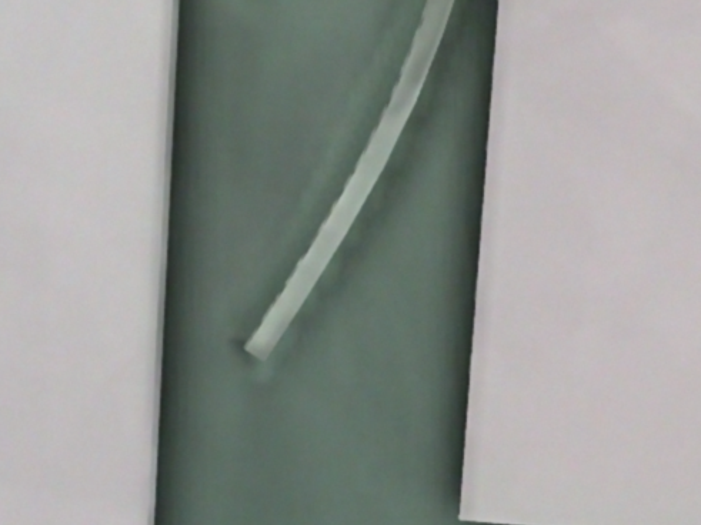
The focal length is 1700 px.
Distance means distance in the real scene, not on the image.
The spot at pixel (554,42) lies at a distance from the spot at pixel (420,4) of about 1.8 centimetres.
The distance separating the spot at pixel (321,417) and the spot at pixel (57,137) is roughly 3.9 centimetres.
The actual distance between the spot at pixel (359,400) and the spot at pixel (646,151) is close to 3.8 centimetres.
The spot at pixel (207,260) lies at roughly 17.4 centimetres from the camera.
The spot at pixel (359,400) lies at roughly 17.3 centimetres from the camera.
The distance between the lens and the spot at pixel (646,151) is 16.2 centimetres.
Seen from the camera, the spot at pixel (554,42) lies at a depth of 16.3 centimetres.
